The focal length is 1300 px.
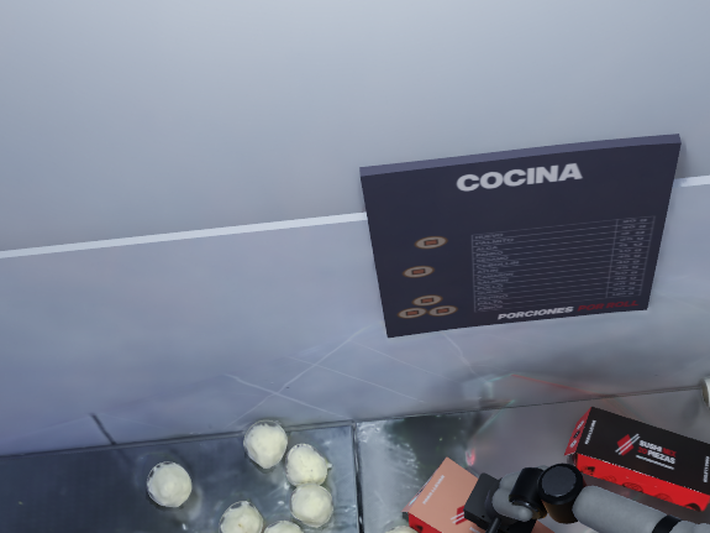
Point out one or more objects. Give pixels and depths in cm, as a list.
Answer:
- rice ball (271, 434): 211.2 cm

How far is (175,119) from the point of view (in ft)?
4.76

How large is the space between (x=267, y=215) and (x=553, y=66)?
425mm

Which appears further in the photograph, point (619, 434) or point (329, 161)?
point (619, 434)

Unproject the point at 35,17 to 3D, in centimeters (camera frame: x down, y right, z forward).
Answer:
(-24.6, -31.7, 129.6)

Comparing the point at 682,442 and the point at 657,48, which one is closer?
the point at 657,48

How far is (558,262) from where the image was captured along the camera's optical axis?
1.75 metres

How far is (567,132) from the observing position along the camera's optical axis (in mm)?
1520

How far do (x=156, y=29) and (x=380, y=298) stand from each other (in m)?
0.60

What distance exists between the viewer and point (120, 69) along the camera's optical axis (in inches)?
54.01

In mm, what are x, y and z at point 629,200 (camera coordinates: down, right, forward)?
(-83, 346, 1627)

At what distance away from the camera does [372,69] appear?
1.40 meters

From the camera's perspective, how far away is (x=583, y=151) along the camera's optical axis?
152.7cm

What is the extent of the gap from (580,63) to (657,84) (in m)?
0.10

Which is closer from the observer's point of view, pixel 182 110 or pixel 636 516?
pixel 182 110

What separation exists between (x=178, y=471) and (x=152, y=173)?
0.71 m

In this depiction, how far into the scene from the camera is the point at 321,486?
81.75 inches

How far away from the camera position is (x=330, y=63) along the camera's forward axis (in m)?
1.38
